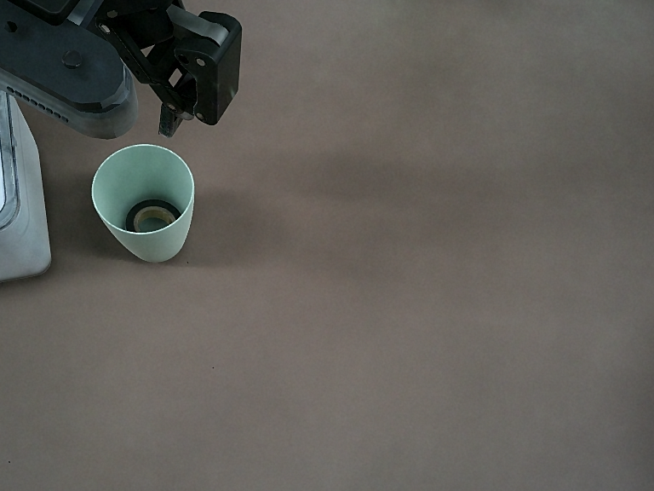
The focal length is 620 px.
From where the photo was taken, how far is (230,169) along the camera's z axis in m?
0.626

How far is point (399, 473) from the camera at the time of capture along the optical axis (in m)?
0.543

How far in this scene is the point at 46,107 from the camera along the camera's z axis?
0.708 ft

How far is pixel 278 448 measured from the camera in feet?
1.754

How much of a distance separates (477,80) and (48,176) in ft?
1.550

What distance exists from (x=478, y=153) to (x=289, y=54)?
23.2cm

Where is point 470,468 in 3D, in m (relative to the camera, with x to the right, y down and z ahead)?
(0.125, 0.195, 0.554)

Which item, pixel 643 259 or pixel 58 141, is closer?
pixel 58 141

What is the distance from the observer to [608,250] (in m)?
0.656

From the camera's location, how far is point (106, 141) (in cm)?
61.7

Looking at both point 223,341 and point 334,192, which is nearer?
point 223,341

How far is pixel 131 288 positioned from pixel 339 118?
28.1 cm

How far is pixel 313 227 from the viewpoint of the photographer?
0.616 metres

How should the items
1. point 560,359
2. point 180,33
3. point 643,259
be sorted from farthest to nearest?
point 643,259 > point 560,359 > point 180,33

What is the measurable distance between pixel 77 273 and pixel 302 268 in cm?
21.1

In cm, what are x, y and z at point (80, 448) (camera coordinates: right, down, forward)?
(-20.7, 17.1, 51.0)

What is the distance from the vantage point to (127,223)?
554 mm

